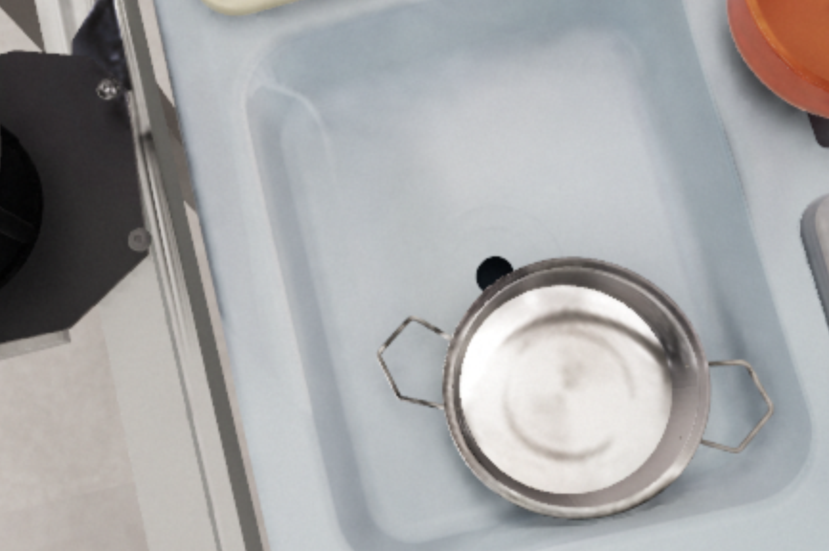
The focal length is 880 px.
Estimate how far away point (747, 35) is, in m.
0.301
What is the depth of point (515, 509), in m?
0.359
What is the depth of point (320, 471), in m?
0.317
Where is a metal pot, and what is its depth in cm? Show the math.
Position in the image: (596, 368)
Edge pixels: (483, 292), (674, 479)
Span in the image = √((674 - 483)² + (479 - 292)²) = 267 px
Real span ≈ 9.7 cm
Depth = focal length · real span / span in the image = 880 · 9.7 / 267 = 32.0 cm
